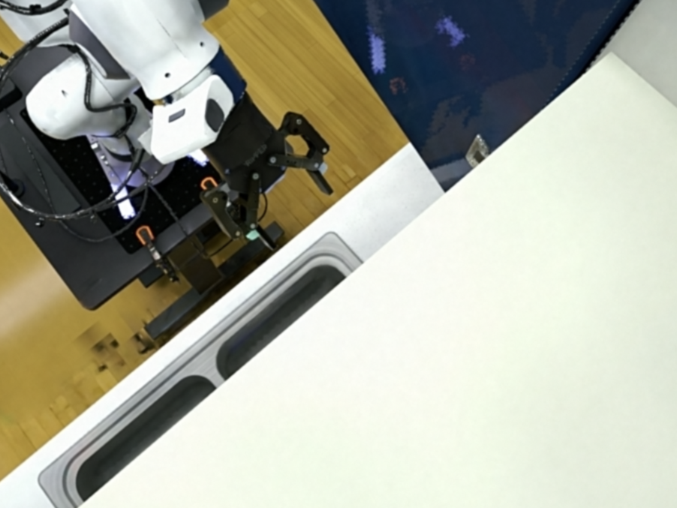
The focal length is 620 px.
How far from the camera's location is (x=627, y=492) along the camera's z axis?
391 millimetres

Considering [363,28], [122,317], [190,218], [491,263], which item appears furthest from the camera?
[122,317]

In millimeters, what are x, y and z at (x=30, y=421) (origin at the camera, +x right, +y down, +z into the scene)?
(-1076, 584, 2129)

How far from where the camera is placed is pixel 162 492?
38.0cm

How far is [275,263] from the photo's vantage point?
142.6 centimetres

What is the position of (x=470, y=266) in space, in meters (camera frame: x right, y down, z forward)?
(0.089, 0.009, 0.426)

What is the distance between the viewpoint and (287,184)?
2400 millimetres

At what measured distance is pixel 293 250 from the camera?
56.54 inches

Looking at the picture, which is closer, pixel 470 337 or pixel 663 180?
pixel 470 337

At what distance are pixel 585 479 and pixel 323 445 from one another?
161mm

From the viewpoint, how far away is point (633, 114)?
461 mm

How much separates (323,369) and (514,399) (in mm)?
123

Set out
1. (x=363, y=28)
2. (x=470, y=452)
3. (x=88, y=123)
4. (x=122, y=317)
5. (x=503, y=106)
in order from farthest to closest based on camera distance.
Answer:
1. (x=122, y=317)
2. (x=88, y=123)
3. (x=363, y=28)
4. (x=503, y=106)
5. (x=470, y=452)

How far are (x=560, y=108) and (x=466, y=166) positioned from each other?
0.310 metres

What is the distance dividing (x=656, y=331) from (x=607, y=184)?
105 mm

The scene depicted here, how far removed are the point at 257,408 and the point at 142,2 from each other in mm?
357

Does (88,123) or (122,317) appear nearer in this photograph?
(88,123)

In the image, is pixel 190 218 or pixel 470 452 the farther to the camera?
pixel 190 218

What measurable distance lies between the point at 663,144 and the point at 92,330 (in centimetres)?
212.3

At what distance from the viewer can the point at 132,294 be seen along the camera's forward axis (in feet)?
7.420

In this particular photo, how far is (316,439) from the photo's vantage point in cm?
39.2

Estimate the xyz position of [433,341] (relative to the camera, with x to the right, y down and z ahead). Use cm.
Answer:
(6.2, 5.7, 41.1)

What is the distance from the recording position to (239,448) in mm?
389
